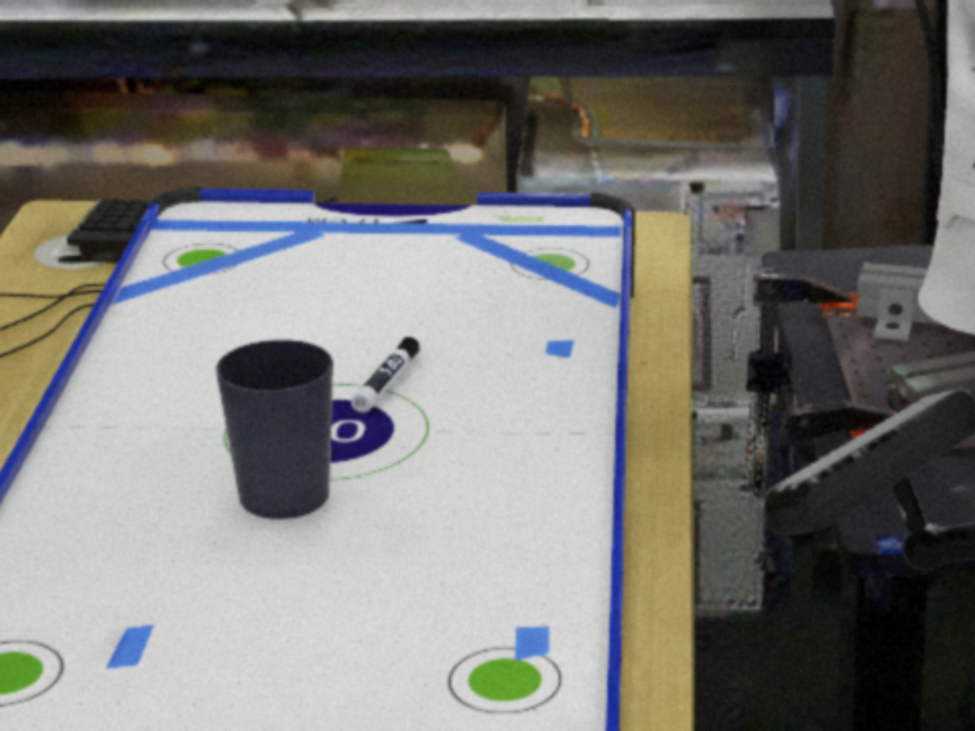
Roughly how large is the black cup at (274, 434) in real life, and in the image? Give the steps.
True span ≈ 14.0 cm
Opposite edges: (274, 339), (274, 519)
Span in the image = 519 - 339 = 180 px
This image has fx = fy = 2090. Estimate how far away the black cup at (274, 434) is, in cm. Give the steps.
Depth = focal length · true span / span in the image = 2090 · 14.0 / 180 = 162.6 cm
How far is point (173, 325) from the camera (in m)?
1.925
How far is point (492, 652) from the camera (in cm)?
146.3
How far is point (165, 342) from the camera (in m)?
1.895
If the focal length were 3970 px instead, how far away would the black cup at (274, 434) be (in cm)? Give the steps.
Depth = focal length · true span / span in the image = 3970 · 14.0 / 180 = 308.8 cm
